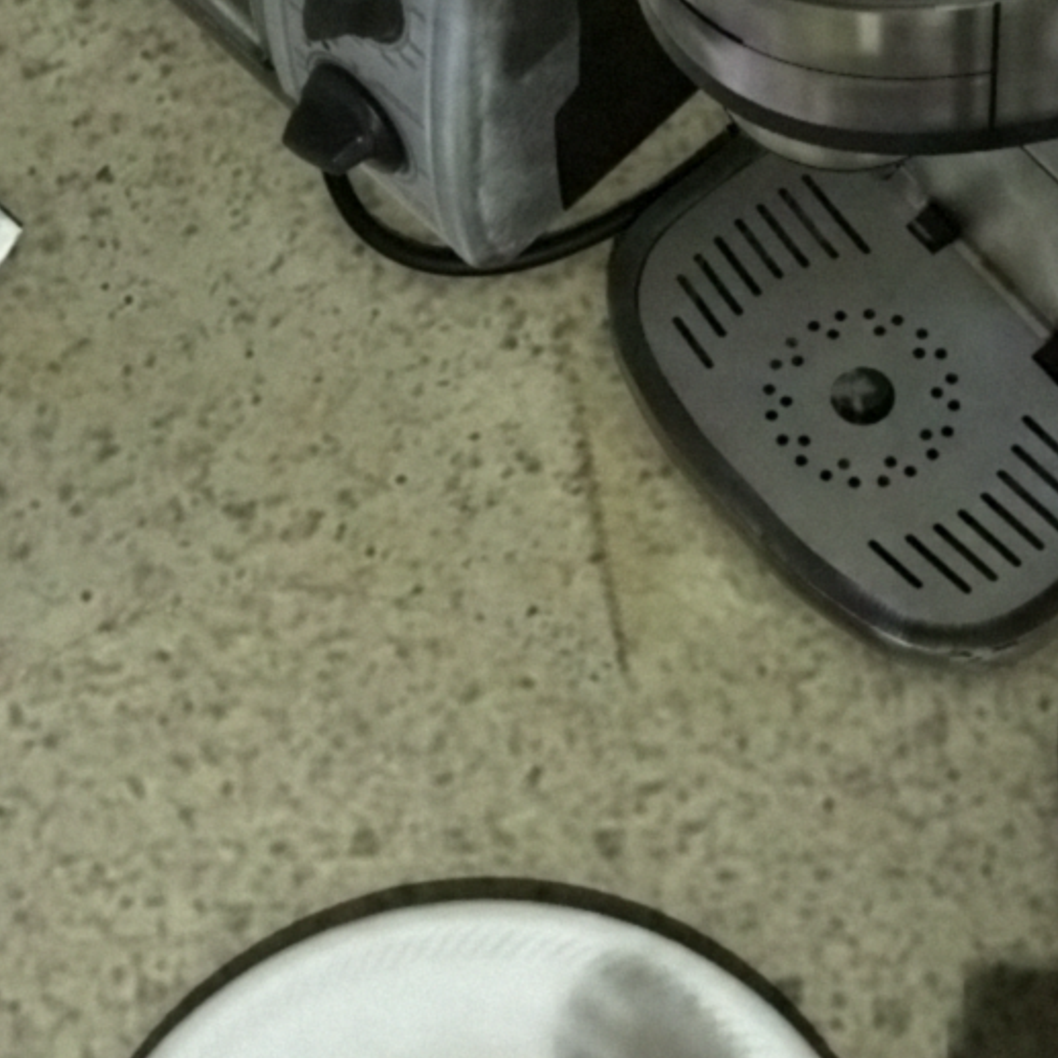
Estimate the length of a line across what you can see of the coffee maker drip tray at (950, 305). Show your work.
Real size ≈ 9.6 cm
Opposite edges: (765, 503), (1006, 274)
Size in the image = √((1006 - 765)² + (503 - 274)²) = 332 px
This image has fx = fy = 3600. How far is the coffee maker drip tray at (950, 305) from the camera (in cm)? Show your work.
Distance from the camera = focal length · real size / size in the image = 3600 · 9.6 / 332 = 104.1 cm
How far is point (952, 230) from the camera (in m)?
1.01
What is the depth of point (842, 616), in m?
0.98
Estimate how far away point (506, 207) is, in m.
0.99
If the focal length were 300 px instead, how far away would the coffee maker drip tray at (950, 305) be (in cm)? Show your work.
Distance from the camera = focal length · real size / size in the image = 300 · 9.6 / 332 = 8.7 cm
